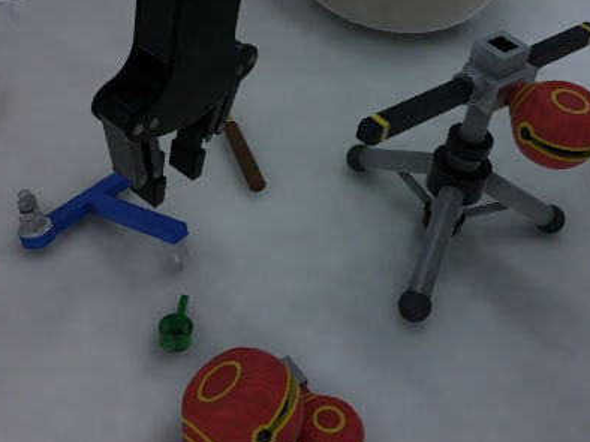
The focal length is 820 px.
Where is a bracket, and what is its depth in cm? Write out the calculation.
Pixel: (38, 234)
Edges: (16, 202), (186, 228)
Span in the image = sqrt((186 - 16)^2 + (228 - 202)^2) = 172 px
Physical span ≈ 9.6 cm
Distance = focal length * physical span / span in the image = 820 * 9.6 / 172 = 45.8 cm
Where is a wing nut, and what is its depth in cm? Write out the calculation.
Pixel: (181, 345)
Edges: (159, 323), (192, 323)
Span in the image = 192 - 159 = 33 px
Physical span ≈ 1.8 cm
Distance = focal length * physical span / span in the image = 820 * 1.8 / 33 = 44.7 cm
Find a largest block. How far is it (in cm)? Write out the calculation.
Pixel: (217, 412)
Edges: (181, 404), (302, 404)
Span in the image = 302 - 181 = 121 px
Physical span ≈ 5.5 cm
Distance = focal length * physical span / span in the image = 820 * 5.5 / 121 = 37.3 cm
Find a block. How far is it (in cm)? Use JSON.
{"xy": [554, 119], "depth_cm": 39.6}
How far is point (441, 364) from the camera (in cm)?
44.0
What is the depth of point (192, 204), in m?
0.513
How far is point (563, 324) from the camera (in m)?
0.472
